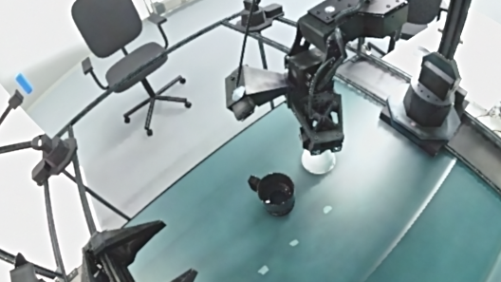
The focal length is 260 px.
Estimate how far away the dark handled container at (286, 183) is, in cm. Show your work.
True size ≈ 9.2 cm
Edges: (269, 173), (274, 216)
Apparent size = √((274 - 269)² + (216 - 173)²) = 43 px
Distance = focal length × true size / apparent size = 260 × 9.2 / 43 = 55.6 cm
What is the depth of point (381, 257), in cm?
47.1
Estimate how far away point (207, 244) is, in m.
0.53
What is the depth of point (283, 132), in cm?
66.2
